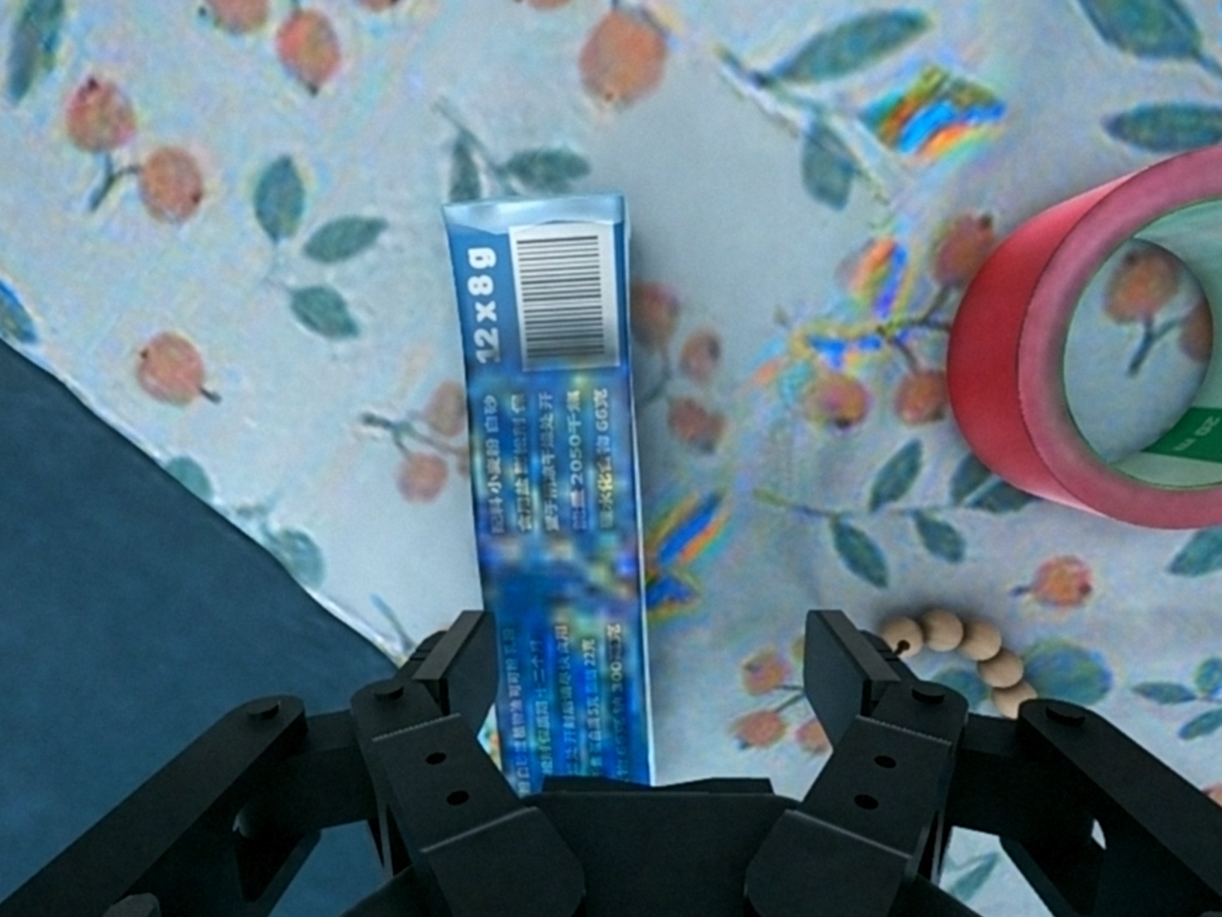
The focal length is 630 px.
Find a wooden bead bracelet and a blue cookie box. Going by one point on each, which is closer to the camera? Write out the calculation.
Wooden bead bracelet: pixel (896, 631), depth ≈ 22.7 cm
Blue cookie box: pixel (530, 318), depth ≈ 16.9 cm
Depths: 16.9 < 22.7
Closer to the camera: blue cookie box
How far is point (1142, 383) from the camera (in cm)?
21.6
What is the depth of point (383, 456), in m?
0.231
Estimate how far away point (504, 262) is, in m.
0.166
